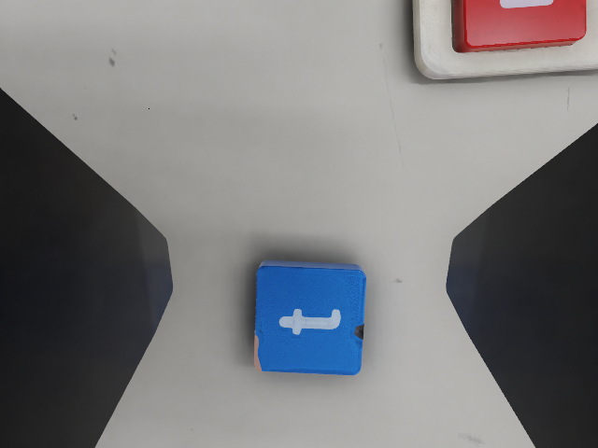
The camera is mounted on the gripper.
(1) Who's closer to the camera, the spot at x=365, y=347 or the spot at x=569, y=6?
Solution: The spot at x=365, y=347 and the spot at x=569, y=6 differ in depth, and the closer of them is the spot at x=569, y=6.
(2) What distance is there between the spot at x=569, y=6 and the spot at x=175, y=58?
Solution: The distance of the spot at x=569, y=6 from the spot at x=175, y=58 is about 10.9 cm.
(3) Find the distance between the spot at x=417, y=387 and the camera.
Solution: By my estimate, the spot at x=417, y=387 is 15.3 cm from the camera.
